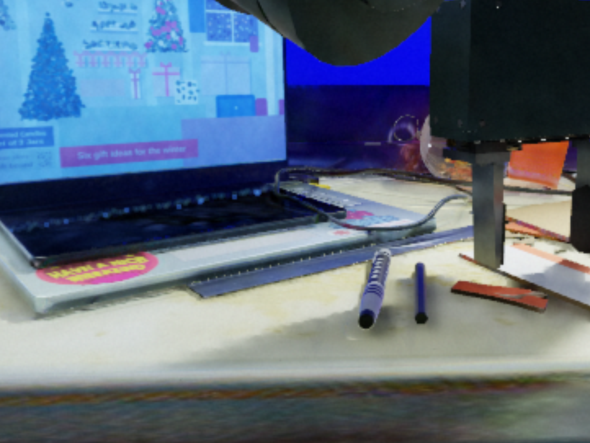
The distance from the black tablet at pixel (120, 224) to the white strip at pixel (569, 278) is 0.33 meters.
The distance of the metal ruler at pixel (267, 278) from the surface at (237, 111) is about 0.29 meters.
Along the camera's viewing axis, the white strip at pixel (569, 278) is 0.44 meters out.
